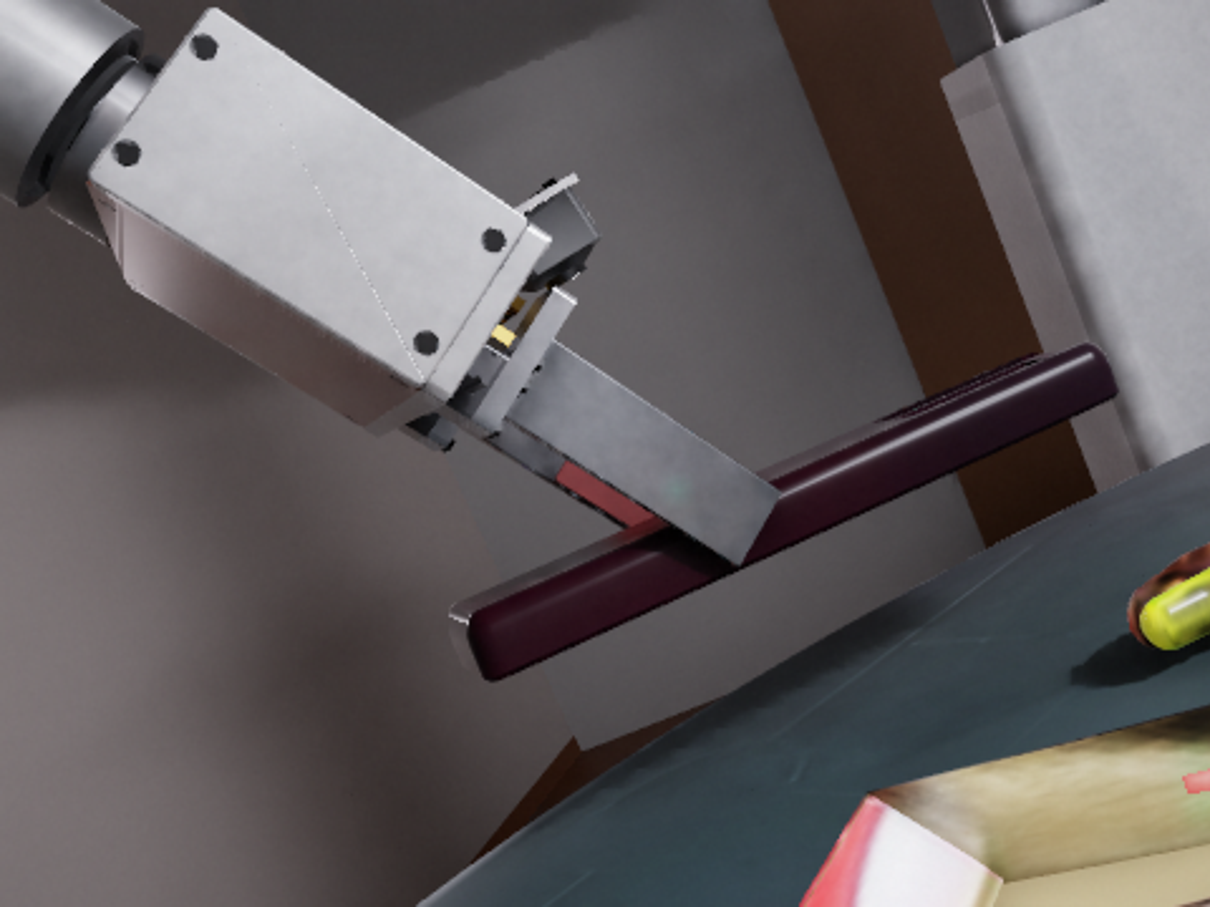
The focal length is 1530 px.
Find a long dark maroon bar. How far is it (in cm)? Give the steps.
Position in the image: (616, 573)
Edges: (456, 651), (1109, 365)
Size in pixels = sqrt((1109 - 456)^2 + (651 - 365)^2) = 713 px
Physical size: about 19.8 cm
Depth = focal length * physical size / size in pixels = 1530 * 19.8 / 713 = 42.5 cm
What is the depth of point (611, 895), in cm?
39.3
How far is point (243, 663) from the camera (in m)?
2.178
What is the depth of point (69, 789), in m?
1.819
